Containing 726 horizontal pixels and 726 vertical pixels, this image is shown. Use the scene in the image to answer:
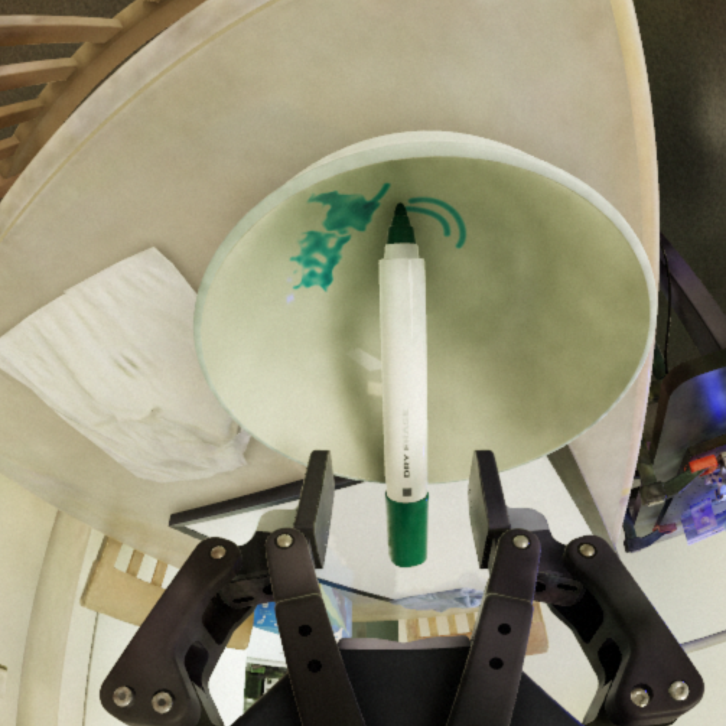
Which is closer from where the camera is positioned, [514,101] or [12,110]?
[514,101]

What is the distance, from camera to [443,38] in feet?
0.374

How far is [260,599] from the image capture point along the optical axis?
0.352 ft

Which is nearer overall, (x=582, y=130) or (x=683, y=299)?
(x=582, y=130)

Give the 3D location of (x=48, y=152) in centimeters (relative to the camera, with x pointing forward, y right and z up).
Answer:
(14.1, -14.8, 9.7)

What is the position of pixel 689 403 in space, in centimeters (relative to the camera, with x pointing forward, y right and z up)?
(30.1, 29.5, -3.6)

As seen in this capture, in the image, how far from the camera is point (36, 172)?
148 millimetres

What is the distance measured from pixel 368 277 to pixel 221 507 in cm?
31.7

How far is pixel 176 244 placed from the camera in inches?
7.21

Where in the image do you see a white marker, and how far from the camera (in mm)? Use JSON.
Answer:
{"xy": [399, 433], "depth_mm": 163}

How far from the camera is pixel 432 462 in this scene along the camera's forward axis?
0.190 meters

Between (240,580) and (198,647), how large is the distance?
0.024m

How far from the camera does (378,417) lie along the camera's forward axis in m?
0.201

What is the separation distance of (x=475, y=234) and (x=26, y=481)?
0.626m

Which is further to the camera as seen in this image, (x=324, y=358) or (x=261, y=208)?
(x=324, y=358)

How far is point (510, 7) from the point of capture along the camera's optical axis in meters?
0.102

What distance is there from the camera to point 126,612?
626 millimetres

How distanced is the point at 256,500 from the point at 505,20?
39.1 cm

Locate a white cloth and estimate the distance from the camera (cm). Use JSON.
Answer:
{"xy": [136, 412], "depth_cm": 26.9}
